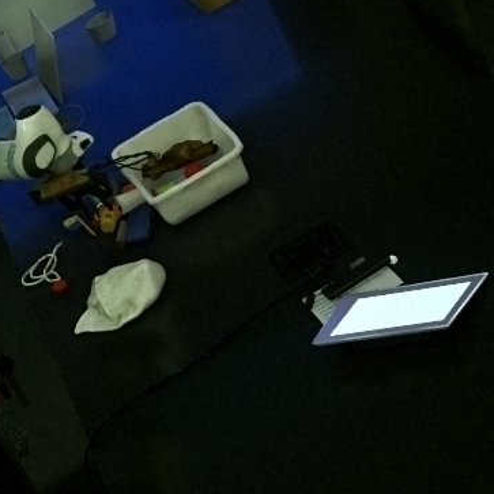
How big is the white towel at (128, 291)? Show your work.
Physical span: about 21.7 cm
Edge pixels: (83, 315), (165, 273)
Span in pixels = sqrt((165 - 83)^2 + (315 - 273)^2) = 92 px
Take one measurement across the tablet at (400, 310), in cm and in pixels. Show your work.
Physical span: about 30.5 cm
Edge pixels: (325, 323), (470, 299)
Span in pixels = sqrt((470 - 325)^2 + (323 - 299)^2) = 147 px
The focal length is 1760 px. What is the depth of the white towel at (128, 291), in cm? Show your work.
Distance from the camera = focal length * physical span / span in pixels = 1760 * 21.7 / 92 = 415.1 cm
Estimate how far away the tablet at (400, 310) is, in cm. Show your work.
Distance from the camera = focal length * physical span / span in pixels = 1760 * 30.5 / 147 = 365.2 cm
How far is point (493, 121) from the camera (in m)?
3.994
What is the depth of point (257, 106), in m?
4.574
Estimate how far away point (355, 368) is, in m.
3.525
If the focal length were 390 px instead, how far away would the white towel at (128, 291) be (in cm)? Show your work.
Distance from the camera = focal length * physical span / span in pixels = 390 * 21.7 / 92 = 92.0 cm
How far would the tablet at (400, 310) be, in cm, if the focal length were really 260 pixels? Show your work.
Distance from the camera = focal length * physical span / span in pixels = 260 * 30.5 / 147 = 53.9 cm
